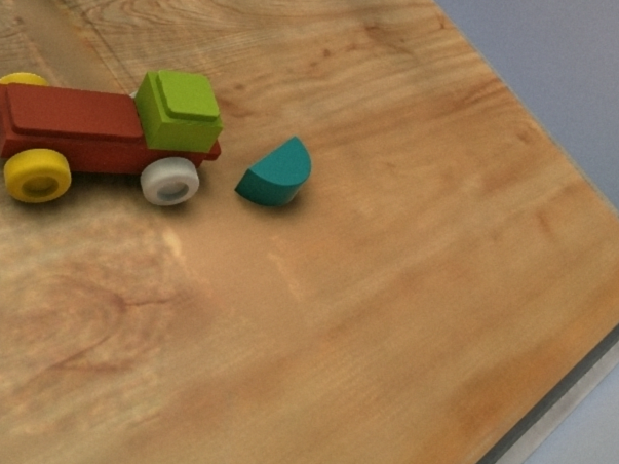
Tell me the distance from the camera to the point at [209, 349]. No need to be exact. 35 centimeters, roughly.
Identify the one closer to the camera: the point at [452, 170] or the teal block at [272, 191]. The teal block at [272, 191], it seems.
Which sits further from the lens, the point at [223, 112] or the point at [228, 294]? The point at [223, 112], it's more distant.
Say which is more distant from the camera: the point at [227, 252] or the point at [5, 418]. The point at [227, 252] is further away.
The point at [262, 254] — depth? No need to be exact. About 40 centimeters from the camera.
what is distance between the point at [209, 349] and the teal block at [272, 191]
No need to be exact. The distance is about 10 centimeters.
